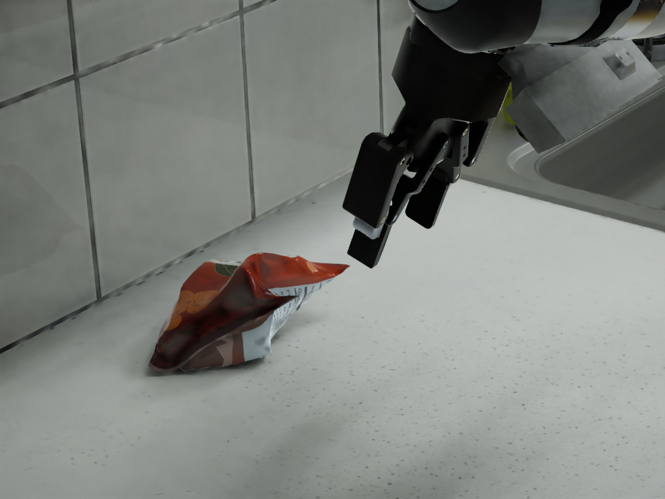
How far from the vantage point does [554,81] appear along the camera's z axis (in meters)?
1.098

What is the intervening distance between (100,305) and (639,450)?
19.29 inches

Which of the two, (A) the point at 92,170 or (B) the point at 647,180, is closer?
(A) the point at 92,170

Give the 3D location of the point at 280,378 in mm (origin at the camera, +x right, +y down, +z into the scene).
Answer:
(-40, 100, 1442)

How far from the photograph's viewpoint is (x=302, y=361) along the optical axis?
57.71 inches

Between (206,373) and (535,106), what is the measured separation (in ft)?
1.545

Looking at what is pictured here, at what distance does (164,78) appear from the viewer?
61.86 inches

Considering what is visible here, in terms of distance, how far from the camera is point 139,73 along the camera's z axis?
1546 mm

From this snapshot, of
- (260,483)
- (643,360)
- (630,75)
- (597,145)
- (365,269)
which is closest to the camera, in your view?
(630,75)

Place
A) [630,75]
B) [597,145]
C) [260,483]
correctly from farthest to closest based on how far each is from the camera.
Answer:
1. [597,145]
2. [260,483]
3. [630,75]

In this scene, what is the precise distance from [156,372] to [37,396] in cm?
9.4

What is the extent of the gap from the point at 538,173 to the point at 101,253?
0.474 m

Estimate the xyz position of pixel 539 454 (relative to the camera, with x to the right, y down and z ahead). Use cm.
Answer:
(14.8, 14.6, 132.7)

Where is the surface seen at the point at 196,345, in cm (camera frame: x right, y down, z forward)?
(-10.6, 7.5, 144.4)

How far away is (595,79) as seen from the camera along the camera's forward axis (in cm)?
112.4

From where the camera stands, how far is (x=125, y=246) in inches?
62.24

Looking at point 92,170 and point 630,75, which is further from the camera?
point 92,170

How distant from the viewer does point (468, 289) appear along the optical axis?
157.4 centimetres

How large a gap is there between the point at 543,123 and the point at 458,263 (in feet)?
1.814

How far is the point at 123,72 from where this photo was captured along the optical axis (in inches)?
60.23

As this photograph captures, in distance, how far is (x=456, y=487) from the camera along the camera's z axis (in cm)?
129.0

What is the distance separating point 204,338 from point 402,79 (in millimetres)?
368

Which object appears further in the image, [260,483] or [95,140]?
[95,140]
